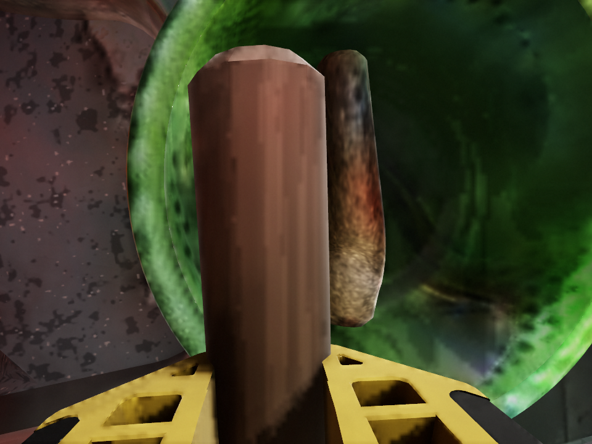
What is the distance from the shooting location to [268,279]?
0.07 meters

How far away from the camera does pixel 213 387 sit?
73 millimetres

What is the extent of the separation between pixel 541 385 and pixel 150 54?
25.3 centimetres

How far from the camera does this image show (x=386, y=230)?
274 millimetres

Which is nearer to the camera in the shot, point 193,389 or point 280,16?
point 193,389

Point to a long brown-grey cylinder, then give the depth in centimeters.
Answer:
(284,353), 7.0 centimeters

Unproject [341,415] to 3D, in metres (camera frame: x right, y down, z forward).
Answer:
(0.007, 0.030, 0.056)

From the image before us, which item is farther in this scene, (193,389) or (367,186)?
(367,186)

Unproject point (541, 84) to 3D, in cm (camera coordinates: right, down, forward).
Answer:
(15.0, -8.4, 22.6)

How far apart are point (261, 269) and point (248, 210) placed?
1.1cm

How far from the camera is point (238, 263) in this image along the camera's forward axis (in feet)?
0.23

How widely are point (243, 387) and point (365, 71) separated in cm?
20.6

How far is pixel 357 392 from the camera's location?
6.9 centimetres

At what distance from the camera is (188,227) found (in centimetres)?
17.4

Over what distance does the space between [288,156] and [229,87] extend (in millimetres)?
17

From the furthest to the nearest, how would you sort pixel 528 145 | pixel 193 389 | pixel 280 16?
pixel 528 145 > pixel 280 16 > pixel 193 389

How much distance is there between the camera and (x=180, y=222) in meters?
0.17

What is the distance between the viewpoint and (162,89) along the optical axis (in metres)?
0.14
